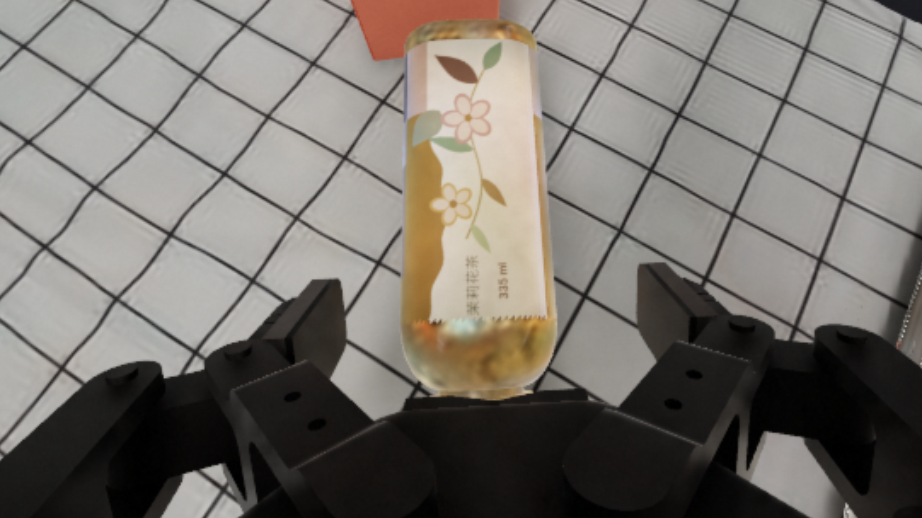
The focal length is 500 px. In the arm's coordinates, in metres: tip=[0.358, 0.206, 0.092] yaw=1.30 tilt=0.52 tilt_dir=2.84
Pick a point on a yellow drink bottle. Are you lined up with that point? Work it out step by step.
Yellow drink bottle: pixel (454, 232)
Spot straight below the gripper: (490, 302)
Gap right in the picture: about -0.012 m
Gap up in the picture: about 0.027 m
Picture right, in the arm's axes = (cos(yaw), sin(yaw)) = (cos(1.30), sin(1.30)) = (0.267, 0.964)
Picture up, in the arm's axes = (-sin(yaw), cos(yaw)) = (-0.964, 0.267)
Move = gap right * picture right + gap up * picture up = -0.012 * (0.267, 0.964) + 0.027 * (-0.964, 0.267) = (-0.029, -0.004) m
Target = tip + move = (0.358, 0.206) + (-0.029, -0.004) = (0.329, 0.202) m
Length of the move = sqrt((-0.029)^2 + (-0.004)^2) = 0.029 m
Lined up (within 0.02 m)? 0.029 >= 0.02, so no
